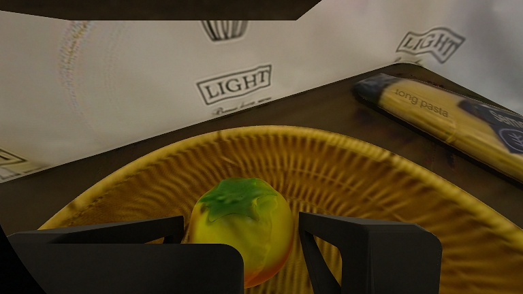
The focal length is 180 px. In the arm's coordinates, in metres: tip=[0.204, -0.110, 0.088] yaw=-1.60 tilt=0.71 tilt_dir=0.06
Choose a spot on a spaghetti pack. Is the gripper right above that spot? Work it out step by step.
Spaghetti pack: pixel (475, 118)
Going straight down, the gripper lands at: (247, 232)
Gap right in the image ≈ 0.230 m
Gap up in the image ≈ 0.103 m
Image right, in the arm's axes = (cos(yaw), sin(yaw)) = (cos(-1.60), sin(-1.60)) = (-0.029, -1.000)
Image up, in the arm's axes = (-sin(yaw), cos(yaw)) = (1.000, -0.029)
Move = gap right * image right + gap up * image up = 0.230 * (-0.029, -1.000) + 0.103 * (1.000, -0.029) = (0.096, -0.233) m
Goal = tip + move = (0.204, -0.110) + (0.096, -0.233) = (0.300, -0.343) m
Distance to move = sqrt(0.096^2 + (-0.233)^2) = 0.252 m
Lined up (within 0.02 m)? 0.252 >= 0.02, so no
